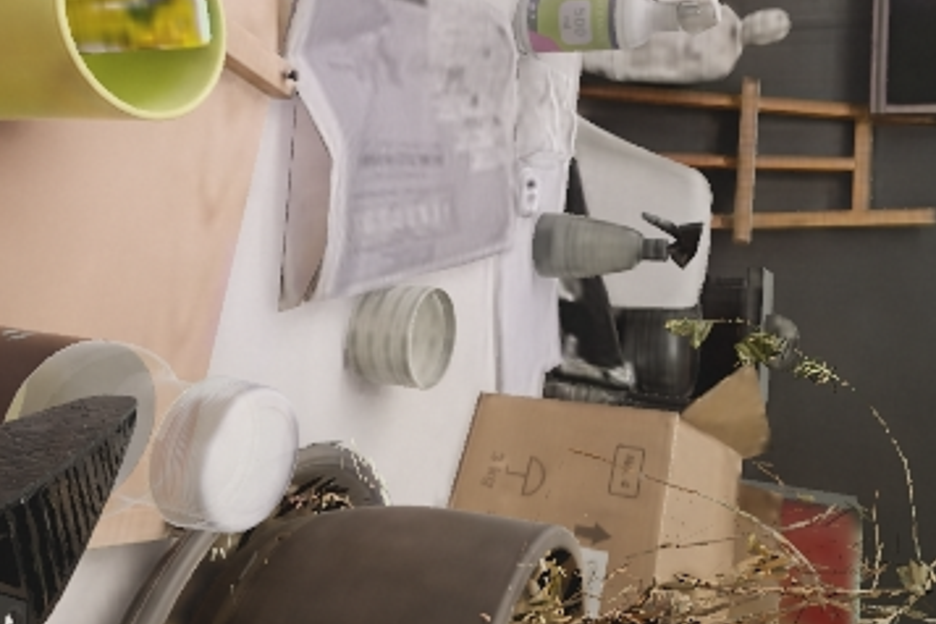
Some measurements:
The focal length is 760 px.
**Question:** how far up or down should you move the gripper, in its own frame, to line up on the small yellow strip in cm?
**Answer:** 8.0 up

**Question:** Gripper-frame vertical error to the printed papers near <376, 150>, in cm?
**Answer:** 5.0 up

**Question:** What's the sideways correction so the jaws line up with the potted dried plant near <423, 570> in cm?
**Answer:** 3.2 right

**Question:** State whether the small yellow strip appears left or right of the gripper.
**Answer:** left

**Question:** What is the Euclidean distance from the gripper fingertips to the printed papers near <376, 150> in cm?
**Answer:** 40.0

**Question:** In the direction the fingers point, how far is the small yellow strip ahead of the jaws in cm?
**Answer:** 12.2

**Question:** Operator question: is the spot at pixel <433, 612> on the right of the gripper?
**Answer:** Yes

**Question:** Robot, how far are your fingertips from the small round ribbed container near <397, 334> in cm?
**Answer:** 39.4

